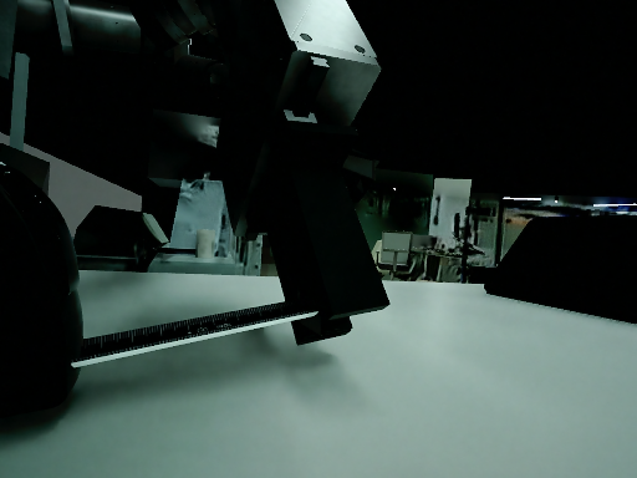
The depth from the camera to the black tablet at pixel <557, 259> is 44.1 cm.
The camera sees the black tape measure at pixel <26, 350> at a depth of 9.4 cm.
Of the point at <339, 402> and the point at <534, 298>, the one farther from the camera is the point at <534, 298>.
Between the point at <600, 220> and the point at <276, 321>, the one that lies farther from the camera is the point at <600, 220>.
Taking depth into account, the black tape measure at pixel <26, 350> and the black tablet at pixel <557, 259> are 52.0 cm apart.
